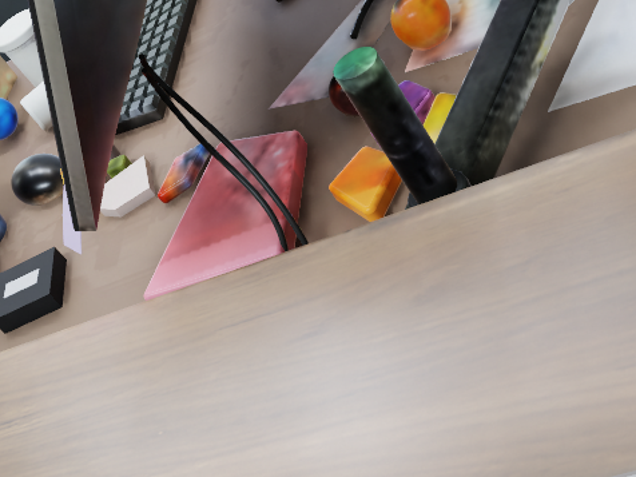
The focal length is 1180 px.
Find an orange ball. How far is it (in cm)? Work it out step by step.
Location: (422, 15)
Opposite edges: (394, 32), (448, 5)
Size in pixels = √((448 - 394)² + (32 - 5)²) = 60 px
Real size ≈ 5.8 cm
Depth = focal length × real size / size in pixels = 1180 × 5.8 / 60 = 114.1 cm
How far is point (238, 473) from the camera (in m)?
0.726
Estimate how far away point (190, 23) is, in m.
1.479
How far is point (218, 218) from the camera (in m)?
1.101
